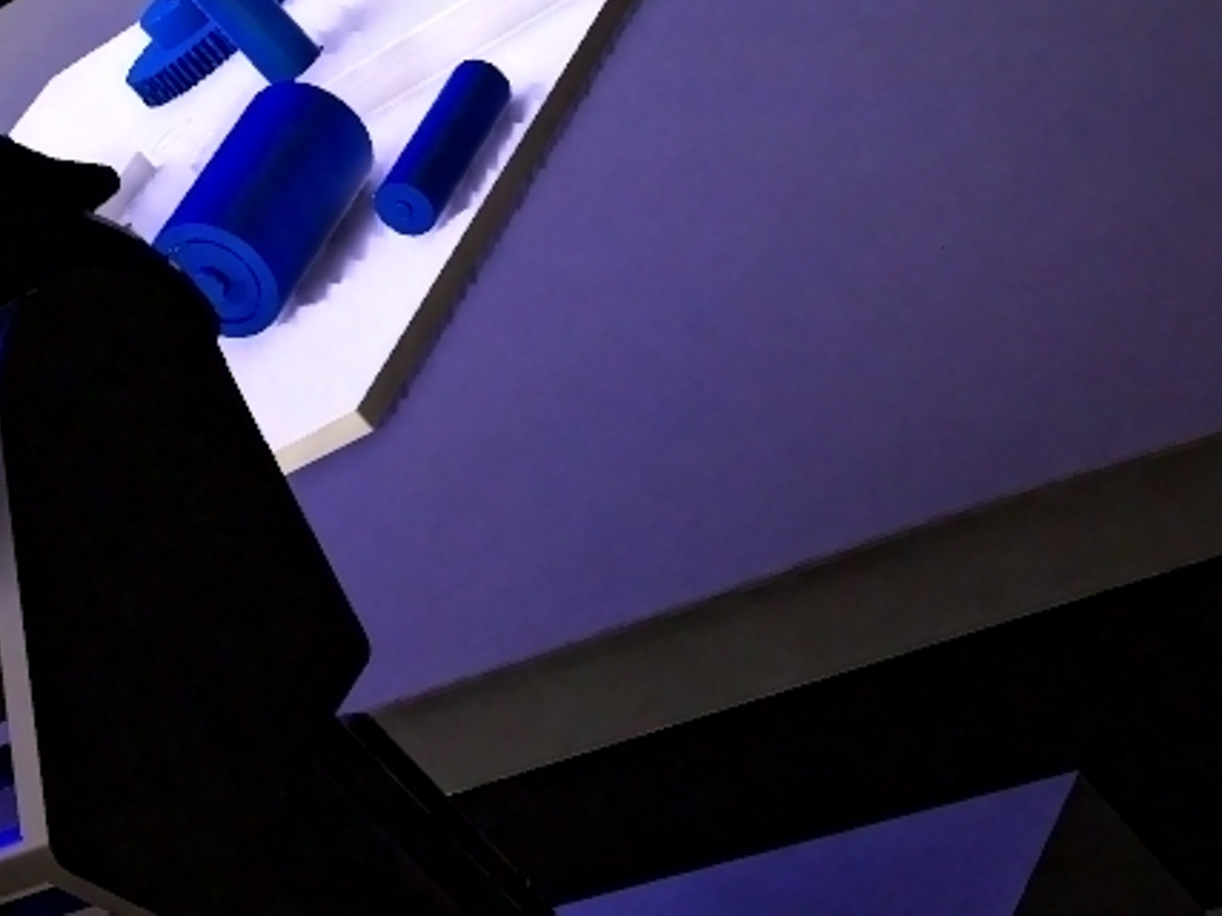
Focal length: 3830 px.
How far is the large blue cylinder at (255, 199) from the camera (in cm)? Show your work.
Real size: about 3.3 cm
Opposite edges: (206, 165), (323, 246)
Apparent size = sqrt((323 - 206)^2 + (246 - 165)^2) = 142 px
Depth = focal length * real size / apparent size = 3830 * 3.3 / 142 = 89.0 cm
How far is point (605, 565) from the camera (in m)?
0.644
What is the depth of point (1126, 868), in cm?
48.7
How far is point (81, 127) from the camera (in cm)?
120.8
